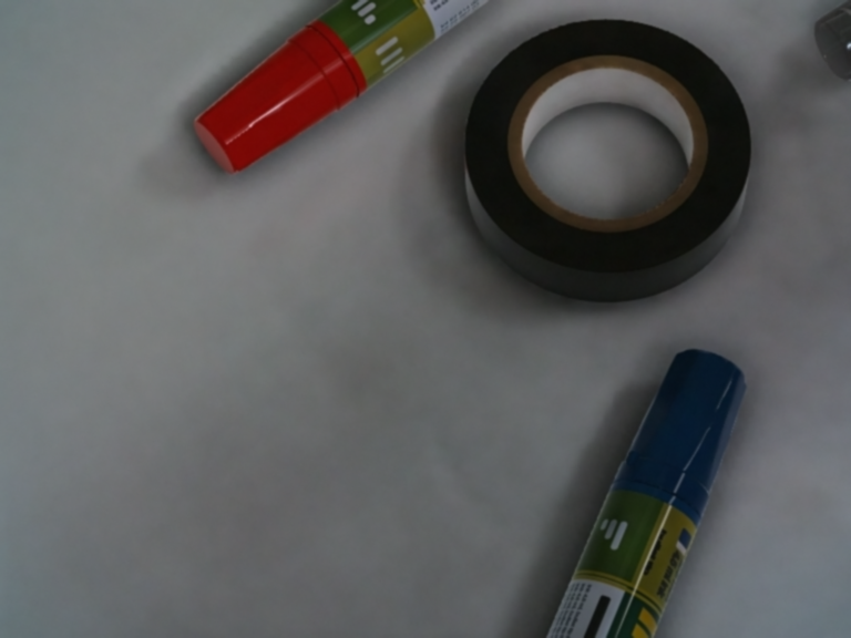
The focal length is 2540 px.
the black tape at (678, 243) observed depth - 21.1 in
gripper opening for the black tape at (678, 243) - 2.4 in
